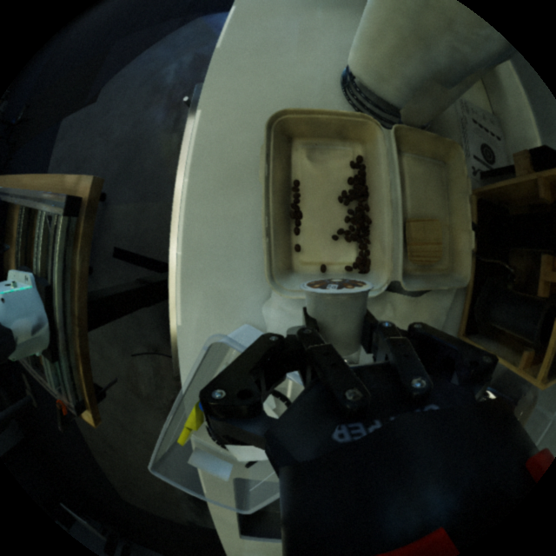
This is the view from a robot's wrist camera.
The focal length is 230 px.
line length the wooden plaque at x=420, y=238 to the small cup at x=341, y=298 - 0.223m
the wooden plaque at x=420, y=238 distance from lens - 0.270m
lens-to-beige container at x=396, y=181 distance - 0.237m
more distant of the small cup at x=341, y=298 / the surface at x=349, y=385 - the small cup at x=341, y=298
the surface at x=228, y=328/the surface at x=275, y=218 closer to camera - the surface at x=275, y=218
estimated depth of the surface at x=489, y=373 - 0.065m
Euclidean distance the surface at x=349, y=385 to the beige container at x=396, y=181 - 0.260m
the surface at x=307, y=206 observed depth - 0.288m
